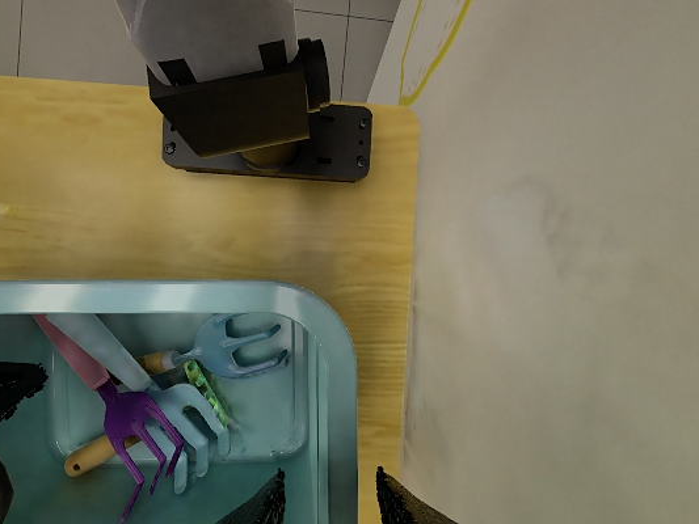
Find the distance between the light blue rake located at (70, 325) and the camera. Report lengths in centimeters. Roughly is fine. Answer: 20
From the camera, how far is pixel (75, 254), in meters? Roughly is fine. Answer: 0.25
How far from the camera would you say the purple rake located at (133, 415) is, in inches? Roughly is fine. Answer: 9
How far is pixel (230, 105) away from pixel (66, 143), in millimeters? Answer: 280
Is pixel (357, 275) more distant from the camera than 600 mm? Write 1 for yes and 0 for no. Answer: 0
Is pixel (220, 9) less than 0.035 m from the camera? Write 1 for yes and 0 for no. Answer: 0
